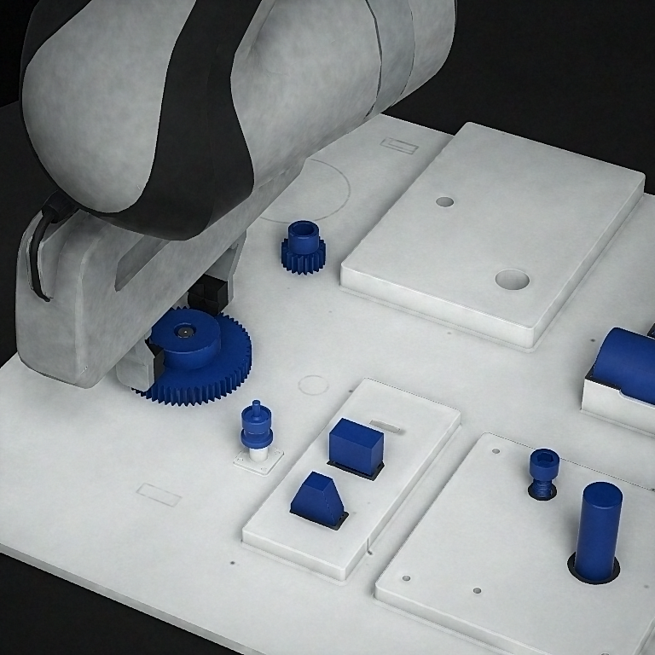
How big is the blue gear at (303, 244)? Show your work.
True size ≈ 2.7 cm
Edges: (303, 220), (303, 273)
Size in pixels = 273 - 220 = 53 px
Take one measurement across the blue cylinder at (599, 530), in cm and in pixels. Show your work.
True size ≈ 1.6 cm
Edges: (579, 528), (617, 533)
Size in pixels = sqrt((617 - 579)^2 + (533 - 528)^2) = 38 px
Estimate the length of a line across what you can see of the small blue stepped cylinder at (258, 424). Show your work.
True size ≈ 1.3 cm
Edges: (241, 424), (270, 424)
Size in pixels = 270 - 241 = 29 px
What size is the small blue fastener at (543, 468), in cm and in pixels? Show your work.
True size ≈ 2.2 cm
Edges: (541, 497), (545, 448)
Size in pixels = sqrt((545 - 541)^2 + (497 - 448)^2) = 49 px
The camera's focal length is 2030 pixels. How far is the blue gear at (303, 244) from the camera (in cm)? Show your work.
Depth = focal length * true size / size in pixels = 2030 * 2.7 / 53 = 103.4 cm
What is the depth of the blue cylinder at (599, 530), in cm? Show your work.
Depth = focal length * true size / size in pixels = 2030 * 1.6 / 38 = 85.5 cm
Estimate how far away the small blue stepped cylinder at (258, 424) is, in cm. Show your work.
Depth = focal length * true size / size in pixels = 2030 * 1.3 / 29 = 91.0 cm
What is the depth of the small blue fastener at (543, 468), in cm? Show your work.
Depth = focal length * true size / size in pixels = 2030 * 2.2 / 49 = 91.1 cm
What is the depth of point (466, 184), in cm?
107.0
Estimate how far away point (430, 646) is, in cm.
83.6
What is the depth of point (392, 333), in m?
0.994
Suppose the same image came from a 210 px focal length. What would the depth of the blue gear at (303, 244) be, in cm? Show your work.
Depth = focal length * true size / size in pixels = 210 * 2.7 / 53 = 10.7 cm
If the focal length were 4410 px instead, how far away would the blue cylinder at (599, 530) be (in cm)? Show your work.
Depth = focal length * true size / size in pixels = 4410 * 1.6 / 38 = 185.7 cm
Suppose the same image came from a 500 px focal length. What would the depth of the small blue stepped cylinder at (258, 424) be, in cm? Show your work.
Depth = focal length * true size / size in pixels = 500 * 1.3 / 29 = 22.4 cm
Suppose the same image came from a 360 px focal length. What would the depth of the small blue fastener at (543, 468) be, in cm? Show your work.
Depth = focal length * true size / size in pixels = 360 * 2.2 / 49 = 16.2 cm
